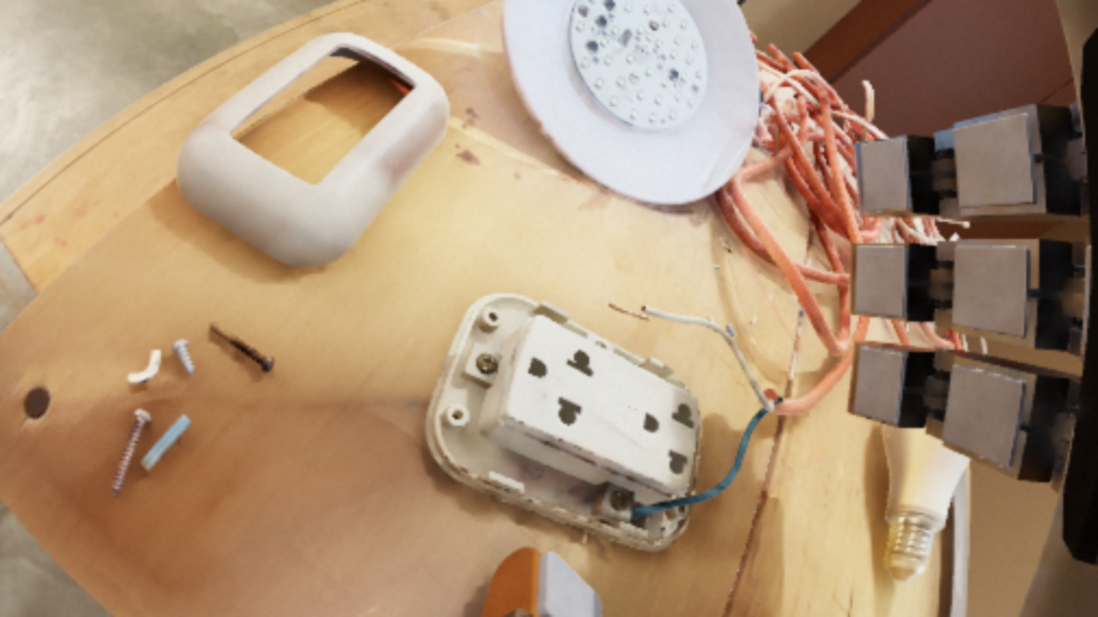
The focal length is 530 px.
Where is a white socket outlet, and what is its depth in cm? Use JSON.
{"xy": [529, 379], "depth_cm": 14.4}
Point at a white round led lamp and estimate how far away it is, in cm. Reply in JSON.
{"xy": [633, 59], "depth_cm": 22.2}
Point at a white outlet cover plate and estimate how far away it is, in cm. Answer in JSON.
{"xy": [255, 211], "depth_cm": 13.1}
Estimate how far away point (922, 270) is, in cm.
15.6
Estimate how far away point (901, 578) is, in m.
0.207
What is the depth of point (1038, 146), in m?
0.092
